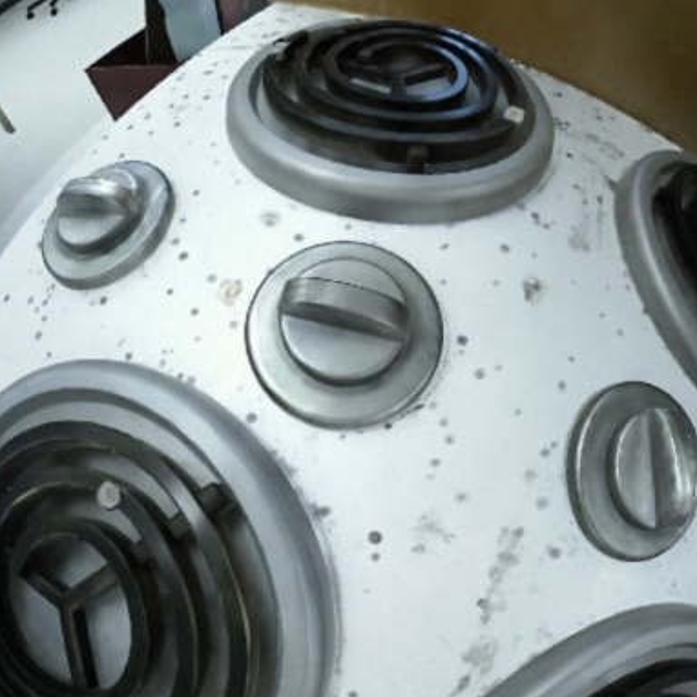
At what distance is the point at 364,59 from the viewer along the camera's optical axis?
0.138m

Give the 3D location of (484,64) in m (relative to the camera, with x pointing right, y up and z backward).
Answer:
(0.054, 0.116, -0.137)

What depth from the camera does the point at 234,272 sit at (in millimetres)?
120

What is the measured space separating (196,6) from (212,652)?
2.970 feet

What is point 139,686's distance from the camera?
0.063 m

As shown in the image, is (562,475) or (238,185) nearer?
(562,475)

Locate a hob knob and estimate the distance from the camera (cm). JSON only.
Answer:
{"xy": [338, 342], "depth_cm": 10.0}

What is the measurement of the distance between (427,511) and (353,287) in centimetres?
5.7

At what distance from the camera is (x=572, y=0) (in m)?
0.125

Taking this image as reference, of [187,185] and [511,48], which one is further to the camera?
[511,48]

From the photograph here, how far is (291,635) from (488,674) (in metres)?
0.052

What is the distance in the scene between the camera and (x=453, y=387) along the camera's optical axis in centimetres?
10.7

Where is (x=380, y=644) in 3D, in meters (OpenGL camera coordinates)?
(0.007, -0.071, -0.083)

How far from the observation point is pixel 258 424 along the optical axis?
0.339 feet

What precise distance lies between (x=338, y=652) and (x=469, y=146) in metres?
0.148

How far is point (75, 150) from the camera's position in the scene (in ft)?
3.088

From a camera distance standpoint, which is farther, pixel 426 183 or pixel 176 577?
pixel 426 183

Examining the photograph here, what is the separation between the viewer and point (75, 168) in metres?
0.140
